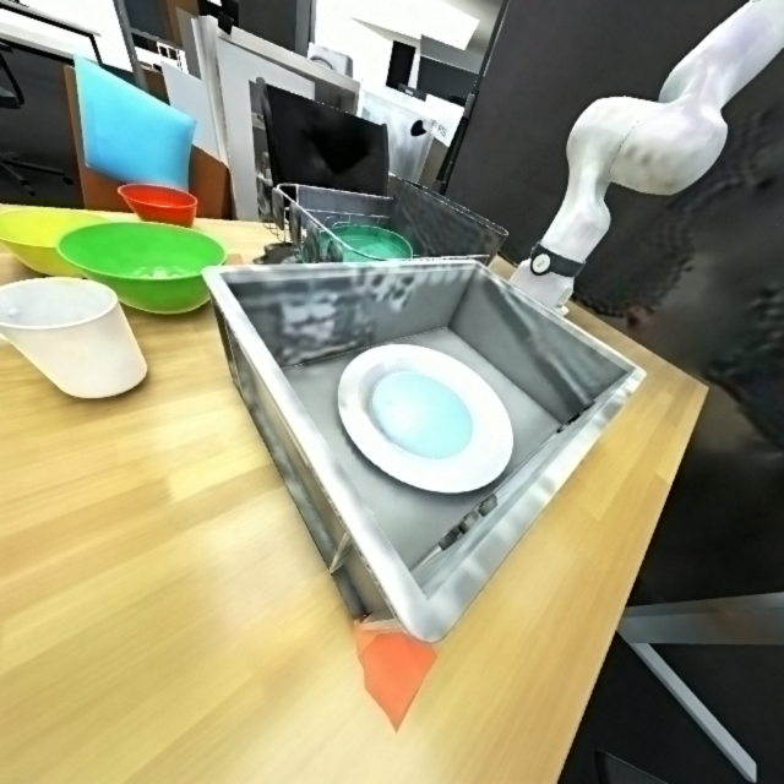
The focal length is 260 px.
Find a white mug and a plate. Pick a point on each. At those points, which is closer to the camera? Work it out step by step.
White mug: at (60, 333), depth ≈ 19.5 cm
Plate: at (419, 435), depth ≈ 31.5 cm
Comparison: 19.5 < 31.5
Closer to the camera: white mug
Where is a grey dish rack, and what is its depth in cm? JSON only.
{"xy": [337, 207], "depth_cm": 56.2}
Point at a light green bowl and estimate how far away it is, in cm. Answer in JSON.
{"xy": [146, 241], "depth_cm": 36.4}
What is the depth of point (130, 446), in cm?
23.0
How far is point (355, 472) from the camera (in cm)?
26.6
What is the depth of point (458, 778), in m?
0.156
